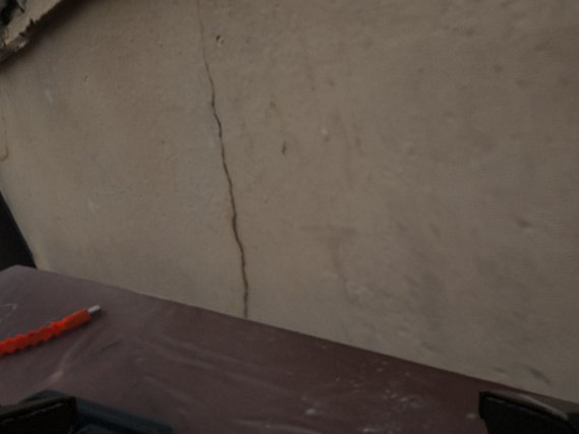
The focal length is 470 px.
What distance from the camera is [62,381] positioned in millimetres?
463

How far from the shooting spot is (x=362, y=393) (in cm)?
32.1

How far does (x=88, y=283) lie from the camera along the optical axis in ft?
2.351

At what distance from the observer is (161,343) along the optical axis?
474 mm

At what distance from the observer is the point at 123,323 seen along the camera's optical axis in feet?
1.784

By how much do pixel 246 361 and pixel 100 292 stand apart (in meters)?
0.351

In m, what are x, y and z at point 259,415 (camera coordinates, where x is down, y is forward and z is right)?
(0.141, 0.333, -0.021)

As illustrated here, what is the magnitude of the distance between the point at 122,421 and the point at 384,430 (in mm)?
181

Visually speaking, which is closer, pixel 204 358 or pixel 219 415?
pixel 219 415

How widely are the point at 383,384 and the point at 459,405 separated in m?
0.054

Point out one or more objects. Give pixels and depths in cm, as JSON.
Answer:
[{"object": "orange flexible shaft", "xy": [45, 333], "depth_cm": 55.6}]

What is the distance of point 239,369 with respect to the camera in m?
0.391

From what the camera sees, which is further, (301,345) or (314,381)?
(301,345)

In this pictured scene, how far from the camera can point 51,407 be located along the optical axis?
8.9cm

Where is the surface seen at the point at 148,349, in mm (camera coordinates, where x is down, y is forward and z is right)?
(133, 471, -141)

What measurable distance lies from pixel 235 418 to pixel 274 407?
0.096ft

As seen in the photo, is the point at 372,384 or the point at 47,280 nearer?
the point at 372,384

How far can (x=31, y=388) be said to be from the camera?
0.469 m
